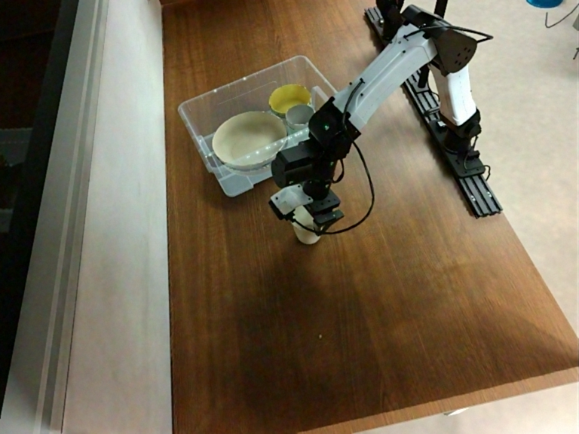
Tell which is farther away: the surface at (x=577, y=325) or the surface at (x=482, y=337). the surface at (x=577, y=325)
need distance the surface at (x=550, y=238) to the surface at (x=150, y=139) 162.4 cm
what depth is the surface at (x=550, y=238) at 168.7 cm
